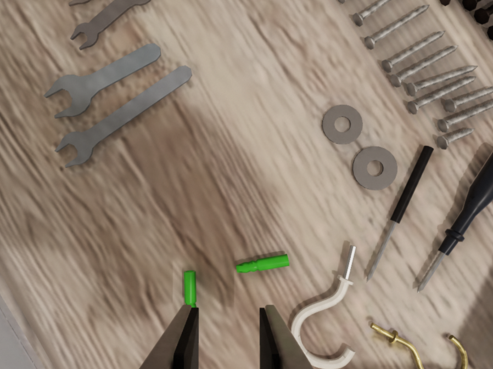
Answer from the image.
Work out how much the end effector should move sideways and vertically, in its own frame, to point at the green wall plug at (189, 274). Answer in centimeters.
2.1 cm left, 2.0 cm up
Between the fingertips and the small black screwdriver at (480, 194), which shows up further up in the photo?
the small black screwdriver at (480, 194)
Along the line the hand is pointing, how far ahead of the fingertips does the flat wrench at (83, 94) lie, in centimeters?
4.7 cm
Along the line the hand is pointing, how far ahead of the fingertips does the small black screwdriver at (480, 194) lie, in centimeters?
3.1 cm
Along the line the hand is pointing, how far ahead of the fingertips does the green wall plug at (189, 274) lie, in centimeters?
4.2 cm
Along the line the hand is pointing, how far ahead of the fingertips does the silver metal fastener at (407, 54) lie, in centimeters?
3.7 cm
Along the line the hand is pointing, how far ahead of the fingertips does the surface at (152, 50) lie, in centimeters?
4.5 cm
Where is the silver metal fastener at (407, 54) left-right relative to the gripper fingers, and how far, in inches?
3.8 in right
